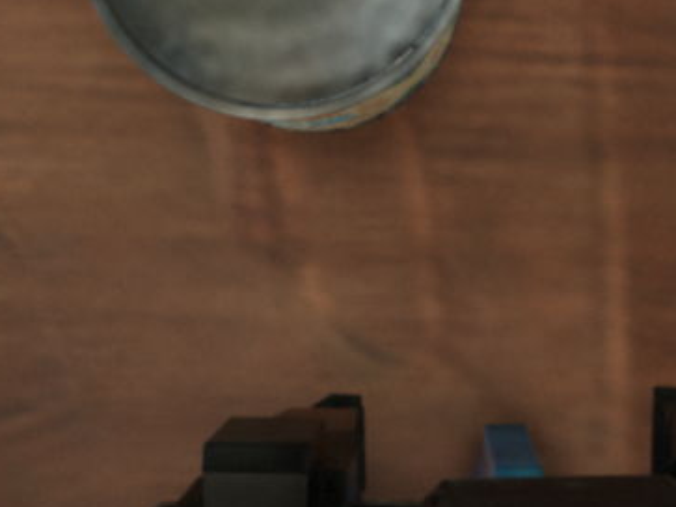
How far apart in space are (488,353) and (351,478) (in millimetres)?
86

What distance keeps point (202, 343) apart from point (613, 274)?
94 mm

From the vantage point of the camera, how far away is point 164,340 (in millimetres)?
202

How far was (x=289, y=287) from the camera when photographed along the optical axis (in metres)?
0.20

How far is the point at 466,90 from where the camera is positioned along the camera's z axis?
19.0 cm

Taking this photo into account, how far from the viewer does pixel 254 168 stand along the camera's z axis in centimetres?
19.6

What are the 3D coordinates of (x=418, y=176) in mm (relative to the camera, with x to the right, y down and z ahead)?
(18, -17, 193)

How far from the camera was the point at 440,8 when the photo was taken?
0.451 ft

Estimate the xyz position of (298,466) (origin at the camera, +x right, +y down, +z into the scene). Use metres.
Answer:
(-0.004, 0.025, 0.106)

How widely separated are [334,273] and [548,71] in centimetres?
6.6

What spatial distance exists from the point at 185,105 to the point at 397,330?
2.73 inches

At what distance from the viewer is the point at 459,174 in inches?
7.56

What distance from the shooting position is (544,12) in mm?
186

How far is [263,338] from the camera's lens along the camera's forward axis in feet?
0.66

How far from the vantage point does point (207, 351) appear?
0.662ft

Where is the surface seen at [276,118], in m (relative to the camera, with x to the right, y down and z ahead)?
(-0.010, -0.022, 0.141)
